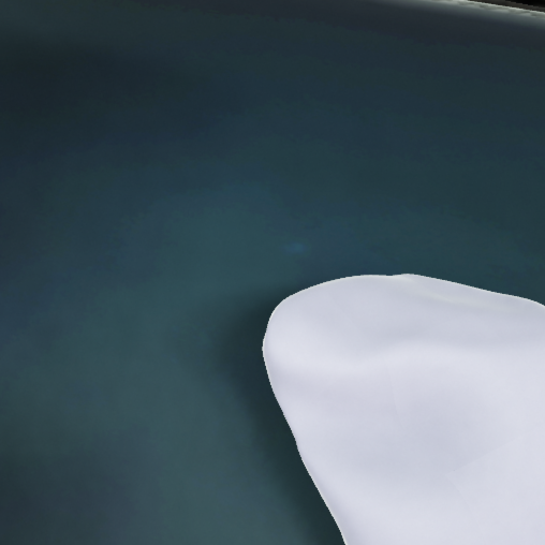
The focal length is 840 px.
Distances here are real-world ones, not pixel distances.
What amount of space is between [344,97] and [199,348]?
0.155 meters

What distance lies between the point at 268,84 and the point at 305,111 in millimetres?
24

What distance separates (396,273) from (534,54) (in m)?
0.154

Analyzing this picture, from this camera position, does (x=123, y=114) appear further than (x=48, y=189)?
Yes

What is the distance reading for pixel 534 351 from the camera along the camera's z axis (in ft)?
0.897

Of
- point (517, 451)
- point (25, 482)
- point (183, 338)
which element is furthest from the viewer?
point (183, 338)

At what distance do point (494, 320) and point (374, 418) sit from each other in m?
0.053

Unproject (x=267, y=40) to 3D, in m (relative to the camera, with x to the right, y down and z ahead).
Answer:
(-0.003, -0.122, 0.440)

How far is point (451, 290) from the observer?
31.6 centimetres

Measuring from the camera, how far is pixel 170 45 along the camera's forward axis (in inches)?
16.93

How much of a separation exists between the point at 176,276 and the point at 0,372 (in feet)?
0.281

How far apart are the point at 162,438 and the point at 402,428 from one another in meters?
0.105

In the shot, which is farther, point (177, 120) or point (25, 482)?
point (177, 120)

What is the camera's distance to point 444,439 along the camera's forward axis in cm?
28.0

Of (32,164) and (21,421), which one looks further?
(32,164)

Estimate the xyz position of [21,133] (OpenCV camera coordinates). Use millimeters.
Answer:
(-118, -65, 390)

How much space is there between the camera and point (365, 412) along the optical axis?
0.293m

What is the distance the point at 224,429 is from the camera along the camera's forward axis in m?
0.348

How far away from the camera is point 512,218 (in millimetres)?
403

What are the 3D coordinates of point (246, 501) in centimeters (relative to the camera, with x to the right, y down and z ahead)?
(-1.1, 9.2, 33.6)

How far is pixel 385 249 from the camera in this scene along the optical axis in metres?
0.391

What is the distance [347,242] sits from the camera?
1.283 feet

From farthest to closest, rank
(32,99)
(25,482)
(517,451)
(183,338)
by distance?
1. (32,99)
2. (183,338)
3. (25,482)
4. (517,451)
